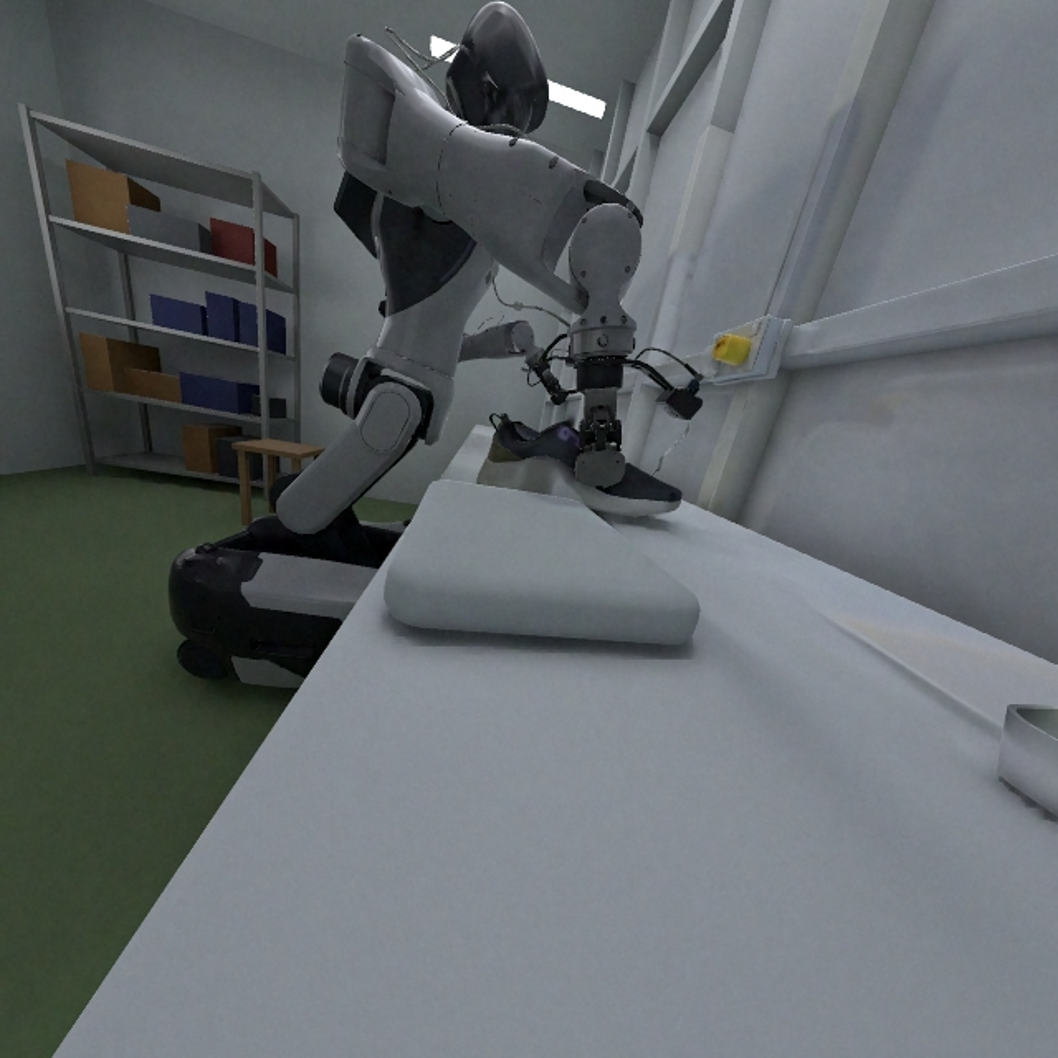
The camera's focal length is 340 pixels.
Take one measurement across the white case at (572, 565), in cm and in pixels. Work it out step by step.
Physical span ≈ 15.2 cm
Edge pixels: (397, 550), (672, 575)
Span in the image = sqrt((672 - 397)^2 + (575 - 550)^2) = 276 px
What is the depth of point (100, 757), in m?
0.728
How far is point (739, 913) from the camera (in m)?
0.080
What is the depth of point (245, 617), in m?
0.818
